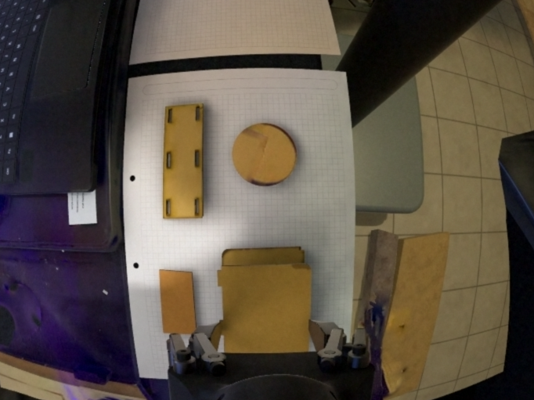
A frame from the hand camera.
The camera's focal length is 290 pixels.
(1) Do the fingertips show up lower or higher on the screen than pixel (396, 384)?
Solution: Higher.
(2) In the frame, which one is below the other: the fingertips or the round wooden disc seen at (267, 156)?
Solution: The fingertips.
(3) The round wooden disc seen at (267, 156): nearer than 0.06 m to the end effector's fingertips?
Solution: No.
